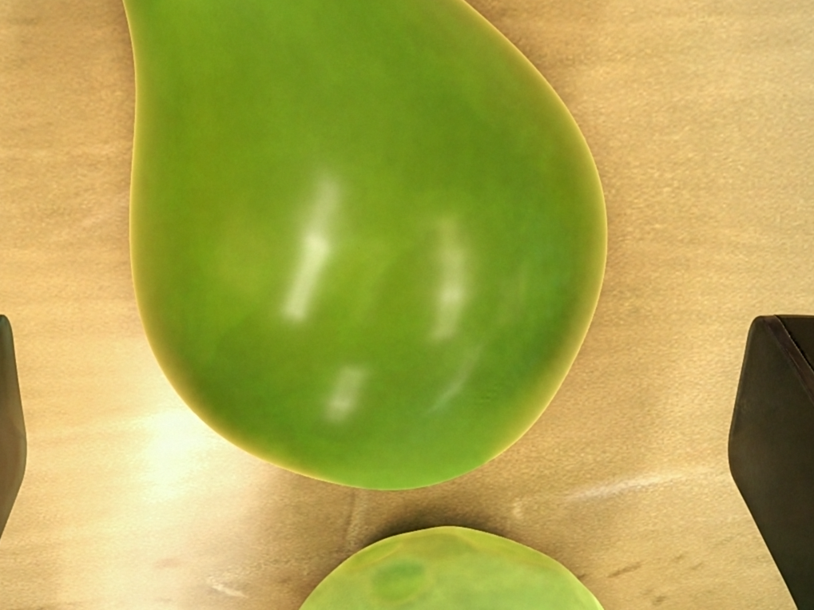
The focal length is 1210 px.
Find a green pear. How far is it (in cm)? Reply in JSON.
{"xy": [371, 209], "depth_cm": 13.5}
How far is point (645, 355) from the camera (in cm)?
21.5
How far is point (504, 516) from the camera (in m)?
0.232
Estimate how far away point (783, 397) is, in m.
0.130
